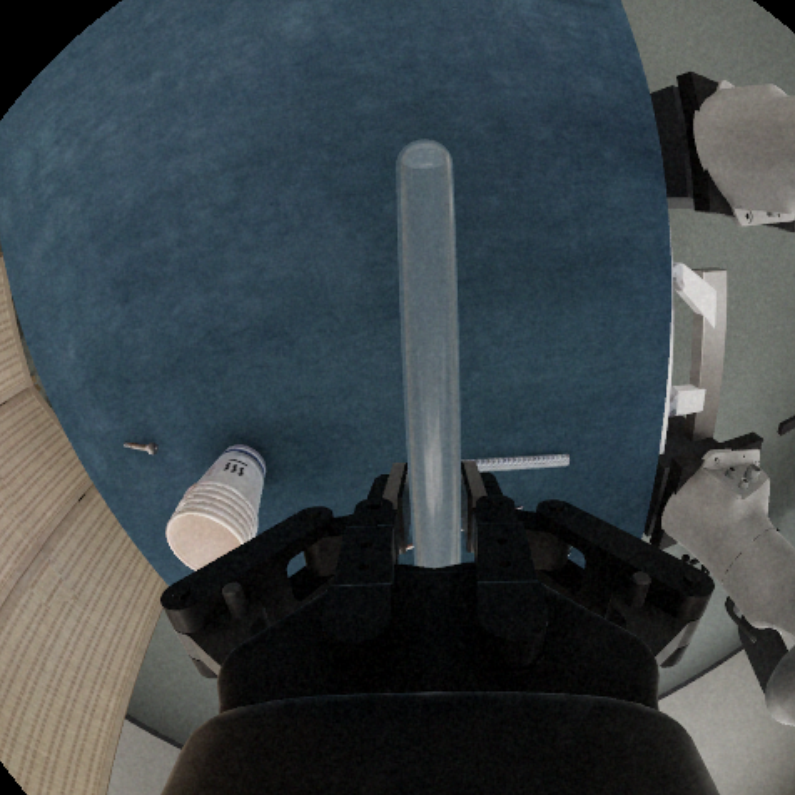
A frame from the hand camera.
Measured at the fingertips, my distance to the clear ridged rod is 25.1 centimeters.
